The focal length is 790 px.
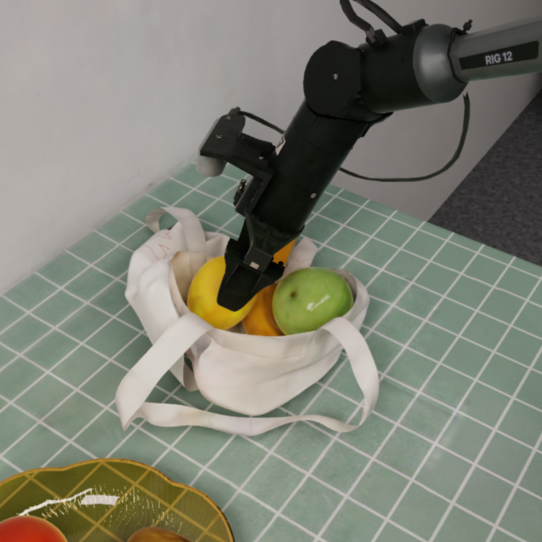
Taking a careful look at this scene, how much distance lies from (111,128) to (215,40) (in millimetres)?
205

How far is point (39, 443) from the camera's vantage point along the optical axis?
27.86 inches

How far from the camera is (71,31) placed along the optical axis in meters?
0.801

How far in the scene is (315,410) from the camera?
0.745 m

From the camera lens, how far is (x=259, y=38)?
110.8 centimetres

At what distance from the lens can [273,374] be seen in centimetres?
71.3

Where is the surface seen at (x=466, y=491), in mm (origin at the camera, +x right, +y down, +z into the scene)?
(169, 190, 682)

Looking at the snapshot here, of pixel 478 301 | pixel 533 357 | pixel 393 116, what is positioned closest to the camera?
pixel 533 357

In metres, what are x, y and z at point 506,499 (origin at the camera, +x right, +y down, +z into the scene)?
(0.202, 0.196, 0.676)

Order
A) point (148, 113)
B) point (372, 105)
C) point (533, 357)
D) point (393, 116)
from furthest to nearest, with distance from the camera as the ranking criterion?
point (393, 116)
point (148, 113)
point (533, 357)
point (372, 105)

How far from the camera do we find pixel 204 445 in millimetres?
711

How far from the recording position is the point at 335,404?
0.751 metres

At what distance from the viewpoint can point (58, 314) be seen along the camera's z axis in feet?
2.737

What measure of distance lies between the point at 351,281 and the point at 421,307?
11.4 cm

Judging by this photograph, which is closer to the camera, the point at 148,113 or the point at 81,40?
the point at 81,40

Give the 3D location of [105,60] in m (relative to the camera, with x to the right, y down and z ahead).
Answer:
(-0.180, -0.229, 0.860)

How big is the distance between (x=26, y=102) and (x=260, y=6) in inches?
16.49

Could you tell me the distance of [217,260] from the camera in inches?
30.03

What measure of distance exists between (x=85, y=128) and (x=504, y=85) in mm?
1808

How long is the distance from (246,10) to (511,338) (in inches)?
21.83

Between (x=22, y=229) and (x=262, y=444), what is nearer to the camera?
(x=262, y=444)

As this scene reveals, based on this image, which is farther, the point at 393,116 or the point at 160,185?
the point at 393,116

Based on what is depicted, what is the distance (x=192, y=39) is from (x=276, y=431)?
20.15 inches
